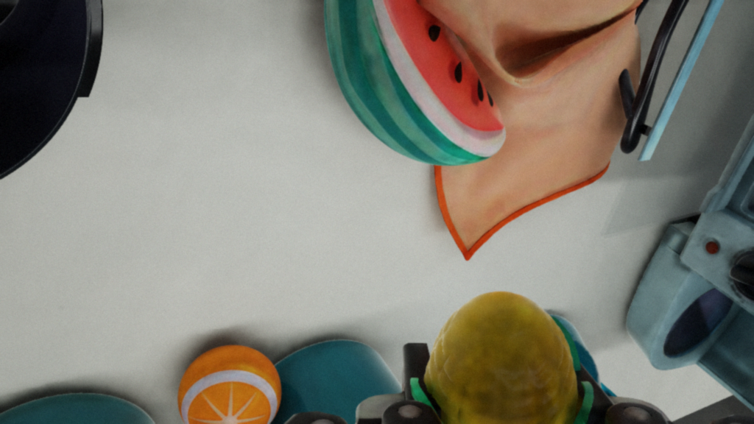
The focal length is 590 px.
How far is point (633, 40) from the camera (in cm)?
32.2
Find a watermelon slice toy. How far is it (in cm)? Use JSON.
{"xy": [370, 44], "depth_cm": 24.1}
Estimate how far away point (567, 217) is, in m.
0.435
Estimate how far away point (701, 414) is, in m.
1.150
